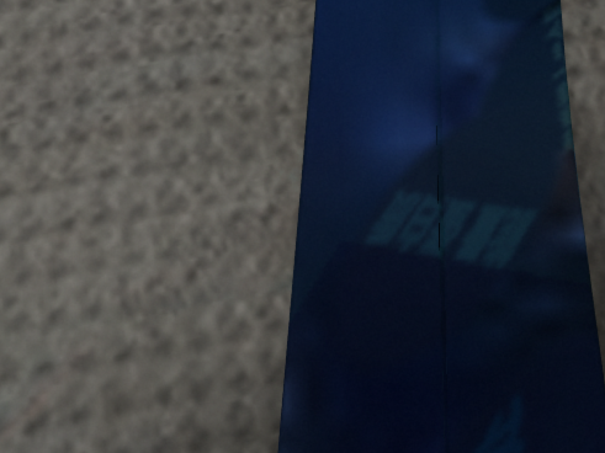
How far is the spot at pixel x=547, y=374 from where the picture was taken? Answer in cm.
About 12.1cm.

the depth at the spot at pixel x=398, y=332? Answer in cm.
About 12.5cm.

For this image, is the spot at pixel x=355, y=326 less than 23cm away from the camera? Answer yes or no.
Yes.

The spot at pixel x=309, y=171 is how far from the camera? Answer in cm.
About 13.9cm.

